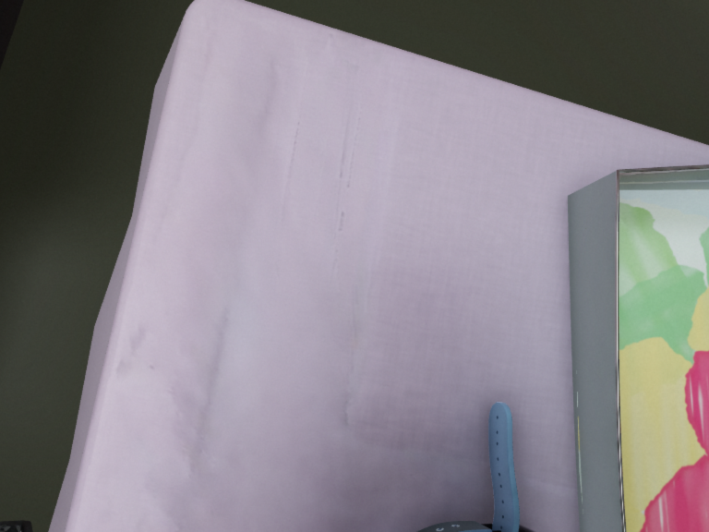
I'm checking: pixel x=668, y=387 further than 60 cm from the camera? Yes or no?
no
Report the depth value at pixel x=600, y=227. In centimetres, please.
about 39.3 cm
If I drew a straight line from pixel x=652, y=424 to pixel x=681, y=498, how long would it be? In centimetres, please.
about 3.6 cm
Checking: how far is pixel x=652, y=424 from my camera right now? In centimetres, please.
about 41.8 cm
